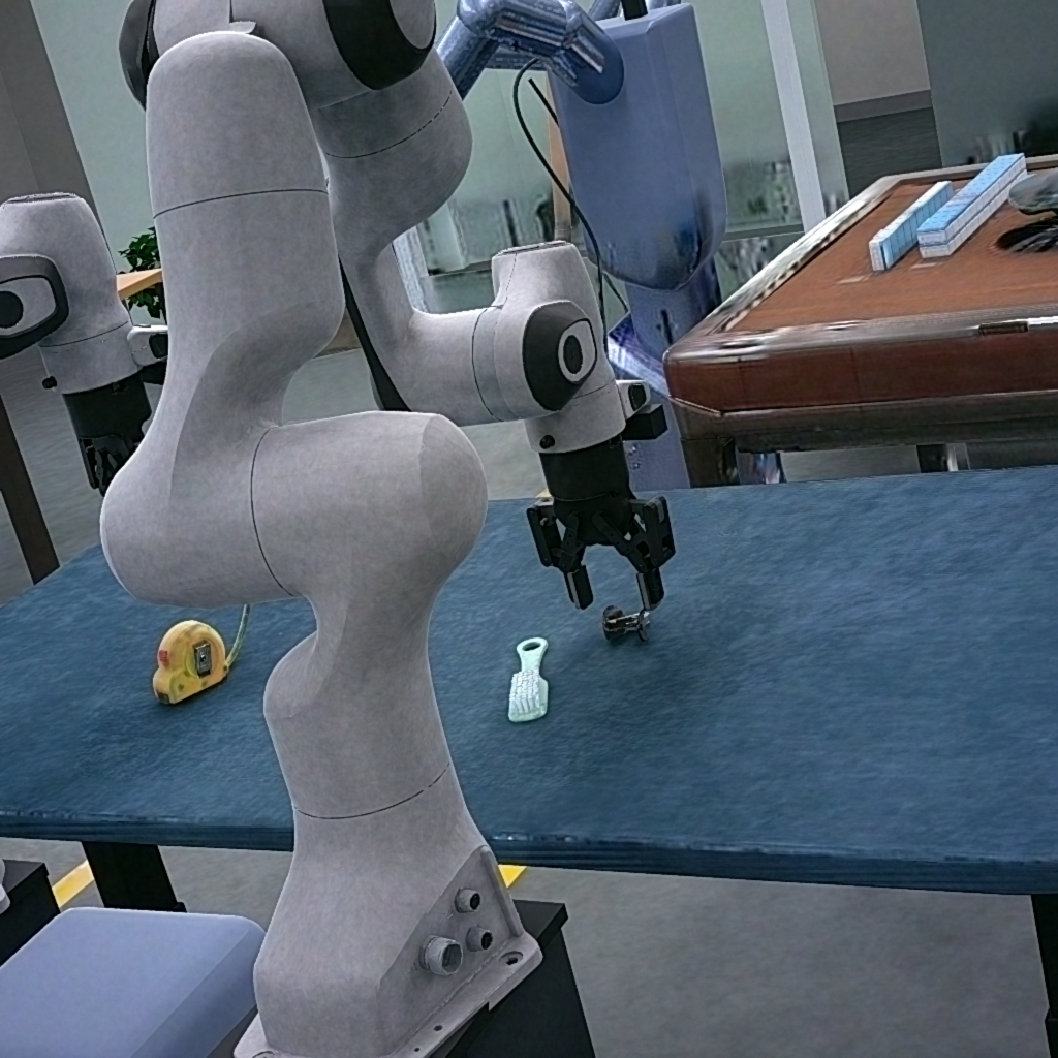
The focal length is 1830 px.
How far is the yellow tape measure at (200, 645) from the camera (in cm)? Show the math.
Real span ~ 6.8 cm
Endpoints: (189, 621), (218, 681)
Span in the image = sqrt((218 - 189)**2 + (681 - 621)**2) = 67 px
Distance = focal length * real span / span in the image = 1830 * 6.8 / 67 = 185.7 cm
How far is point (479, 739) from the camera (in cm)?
157.9
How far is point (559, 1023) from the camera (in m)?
1.30
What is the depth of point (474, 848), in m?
1.21
